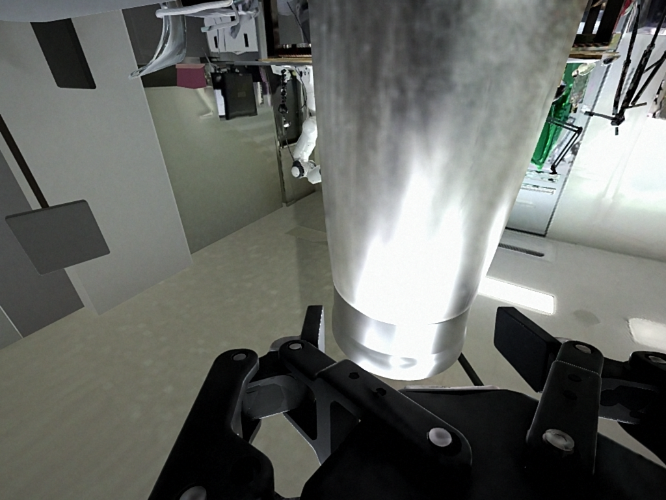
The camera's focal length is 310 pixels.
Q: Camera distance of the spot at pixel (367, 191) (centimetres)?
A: Roughly 11.3 cm.
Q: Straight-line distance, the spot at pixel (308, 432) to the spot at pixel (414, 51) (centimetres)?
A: They're about 11.9 cm apart.
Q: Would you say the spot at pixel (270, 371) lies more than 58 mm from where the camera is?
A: yes
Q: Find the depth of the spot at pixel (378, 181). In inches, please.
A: Its depth is about 4.3 in.
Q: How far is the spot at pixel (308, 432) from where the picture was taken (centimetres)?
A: Its depth is about 10.1 cm.
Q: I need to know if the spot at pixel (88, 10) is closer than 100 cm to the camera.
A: yes
